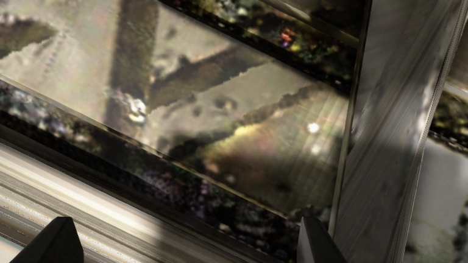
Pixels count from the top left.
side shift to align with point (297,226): 0.032 m to the right
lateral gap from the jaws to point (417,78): 0.065 m to the right
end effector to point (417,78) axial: 0.059 m
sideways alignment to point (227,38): 0.007 m to the right
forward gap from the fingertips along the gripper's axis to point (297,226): 0.044 m
